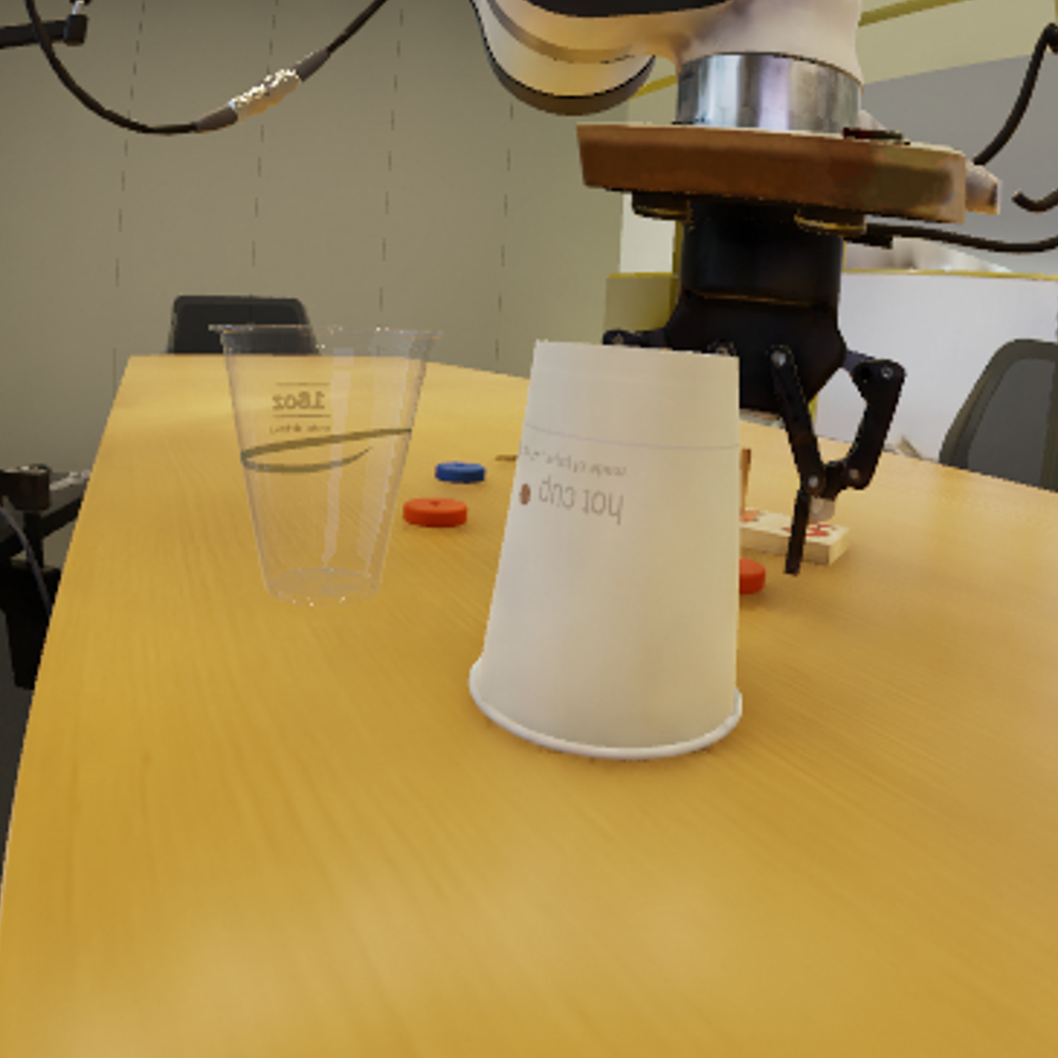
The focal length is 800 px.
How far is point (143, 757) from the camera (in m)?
0.188
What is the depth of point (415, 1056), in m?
0.106
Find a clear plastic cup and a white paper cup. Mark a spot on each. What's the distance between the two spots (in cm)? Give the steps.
Clear plastic cup: at (355, 386), depth: about 28.0 cm
White paper cup: at (633, 613), depth: about 20.5 cm
Offset in the image plane: about 11.0 cm
Depth offset = 28.0 - 20.5 = 7.5 cm
Distance = sqrt(offset in the image plane^2 + depth offset^2) = sqrt(11.0^2 + 7.5^2) = 13.3 cm
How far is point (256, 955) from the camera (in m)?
0.126
